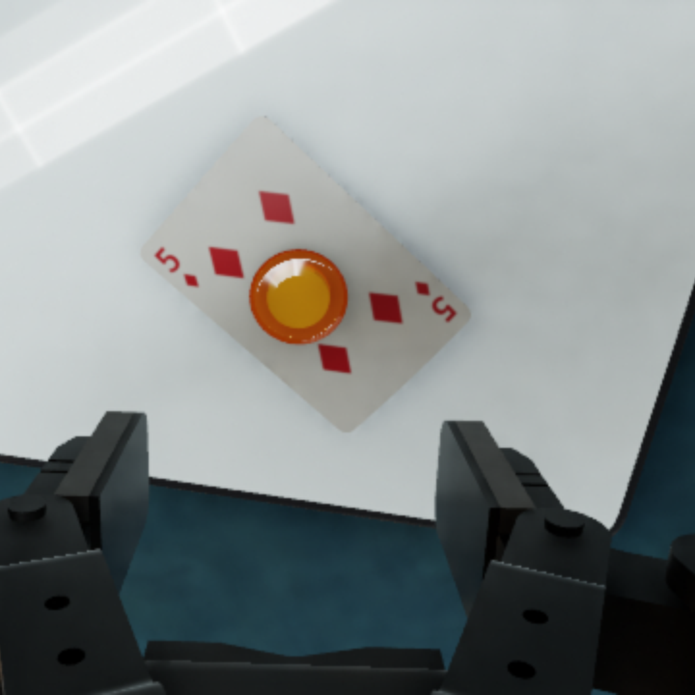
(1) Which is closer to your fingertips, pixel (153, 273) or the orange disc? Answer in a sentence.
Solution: Comparing pixel (153, 273) with the orange disc, the fingertips are nearer to the orange disc.
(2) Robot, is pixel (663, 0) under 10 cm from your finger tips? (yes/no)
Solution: No
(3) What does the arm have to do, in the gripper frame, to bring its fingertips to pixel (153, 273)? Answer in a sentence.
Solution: Measured from the fingertips in the tool frame, pixel (153, 273) lies 4.2 cm to the left, 1.4 cm up and 11.0 cm forward.
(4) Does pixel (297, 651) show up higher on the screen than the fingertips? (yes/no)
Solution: No.
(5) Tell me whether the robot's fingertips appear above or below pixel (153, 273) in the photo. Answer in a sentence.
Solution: In the photo, the robot's fingertips are below pixel (153, 273).
